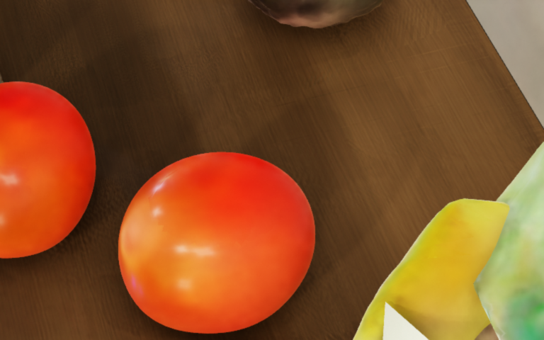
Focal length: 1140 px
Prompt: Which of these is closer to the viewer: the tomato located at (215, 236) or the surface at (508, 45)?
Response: the tomato located at (215, 236)

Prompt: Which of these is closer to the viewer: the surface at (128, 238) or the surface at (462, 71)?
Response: the surface at (128, 238)

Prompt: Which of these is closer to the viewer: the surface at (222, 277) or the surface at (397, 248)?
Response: the surface at (222, 277)

